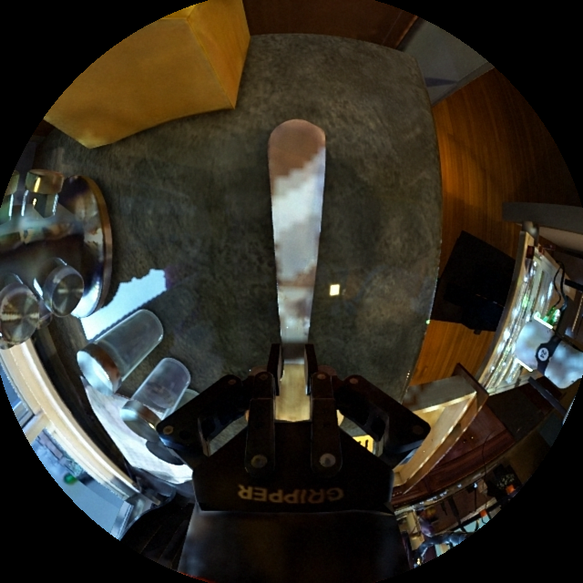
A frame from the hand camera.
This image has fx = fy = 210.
nearest pick (the spatula near (296, 145), point (234, 462)): Point (234, 462).
which farther point (473, 282) vs the spice jar near (165, 381): Point (473, 282).
viewer distance to point (143, 442): 9 inches.
nearer to lens (point (65, 244) / point (84, 265)): Point (65, 244).
point (301, 219) camera depth: 5 inches.
point (112, 141) depth: 5 inches.
